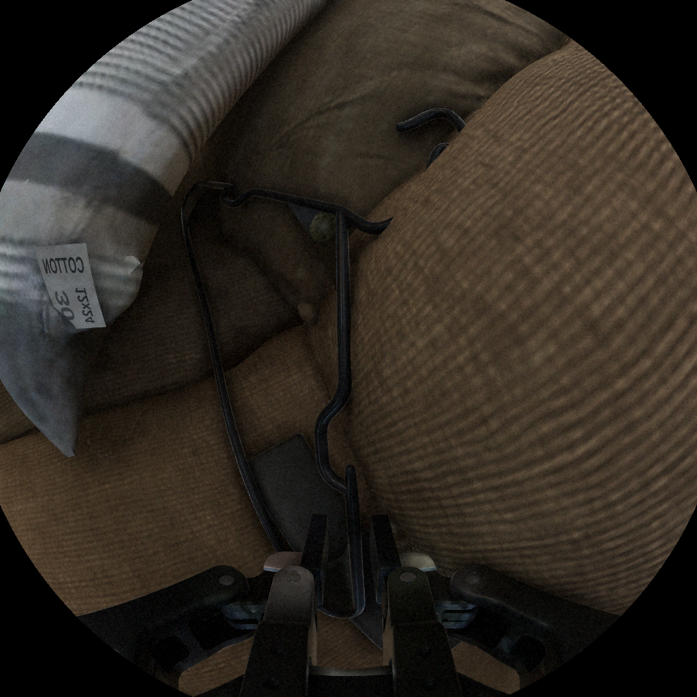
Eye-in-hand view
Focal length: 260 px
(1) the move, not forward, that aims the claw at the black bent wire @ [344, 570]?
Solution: Translate 0.1 in to the left and 1.3 in down.
